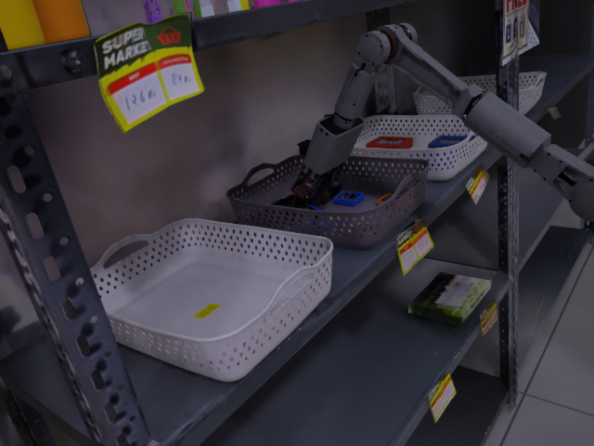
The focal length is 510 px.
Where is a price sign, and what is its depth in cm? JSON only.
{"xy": [417, 242], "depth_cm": 89.7}
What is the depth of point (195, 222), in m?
0.89
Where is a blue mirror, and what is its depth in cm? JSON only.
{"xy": [354, 197], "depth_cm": 101.5}
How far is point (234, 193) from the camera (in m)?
1.00
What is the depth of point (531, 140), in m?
0.63
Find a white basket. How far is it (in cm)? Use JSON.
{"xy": [211, 316], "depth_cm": 72.8}
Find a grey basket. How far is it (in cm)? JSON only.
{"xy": [374, 189], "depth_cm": 104.9}
